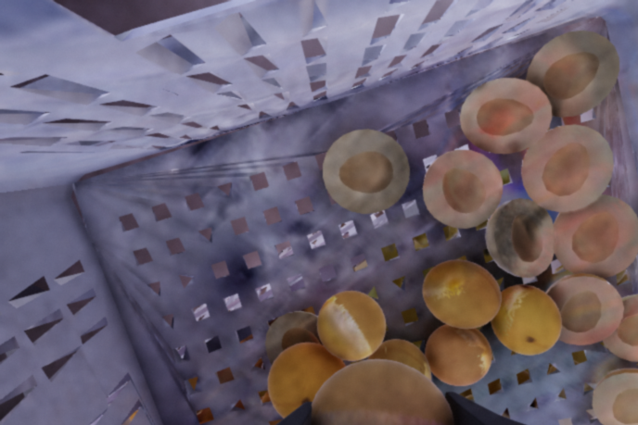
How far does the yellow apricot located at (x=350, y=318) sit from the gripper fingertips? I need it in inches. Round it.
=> about 4 inches
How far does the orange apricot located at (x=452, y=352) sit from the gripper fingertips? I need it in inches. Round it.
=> about 5 inches
